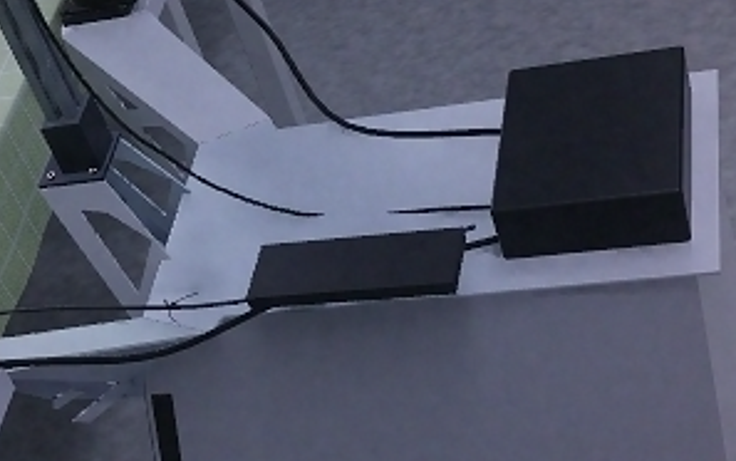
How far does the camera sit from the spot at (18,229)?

1.6 metres

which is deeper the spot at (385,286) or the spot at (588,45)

the spot at (588,45)

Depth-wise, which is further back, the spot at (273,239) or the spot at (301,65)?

the spot at (301,65)

